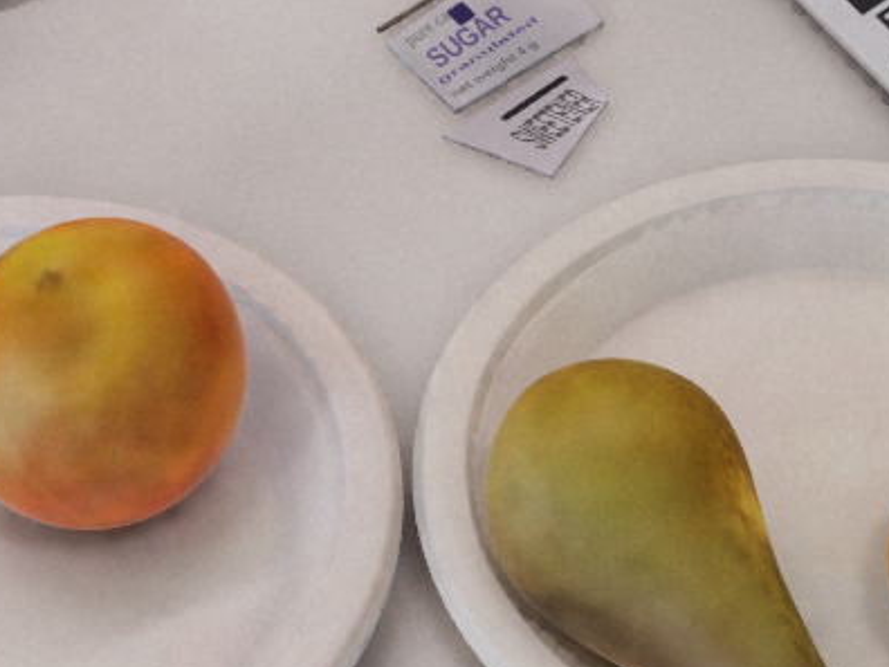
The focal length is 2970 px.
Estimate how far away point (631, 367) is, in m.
0.72
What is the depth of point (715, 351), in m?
0.81
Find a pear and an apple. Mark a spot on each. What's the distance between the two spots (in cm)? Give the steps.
Pear: at (634, 578), depth ≈ 69.0 cm
Apple: at (106, 416), depth ≈ 71.6 cm
Offset in the image plane ≈ 13.1 cm
Depth offset = 71.6 − 69.0 = 2.6 cm
Total distance = √(offset in the image plane² + depth offset²) = √(13.1² + 2.6²) = 13.4 cm
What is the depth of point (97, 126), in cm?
88.4
